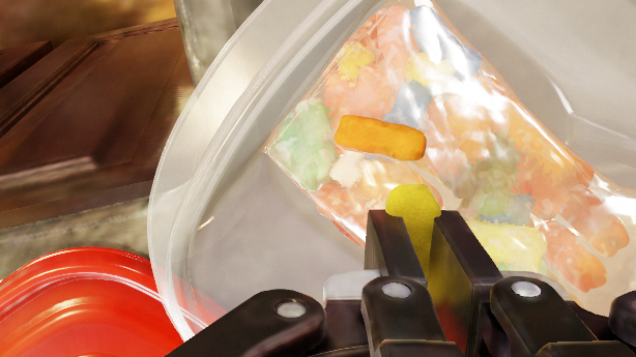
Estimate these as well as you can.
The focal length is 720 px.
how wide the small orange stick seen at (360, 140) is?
The small orange stick seen at (360, 140) is roughly 1.2cm across.
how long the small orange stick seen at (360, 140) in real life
Lengthwise, the small orange stick seen at (360, 140) comes in at around 3.0cm.
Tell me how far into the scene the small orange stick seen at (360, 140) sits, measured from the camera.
The depth of the small orange stick seen at (360, 140) is 23.3cm.
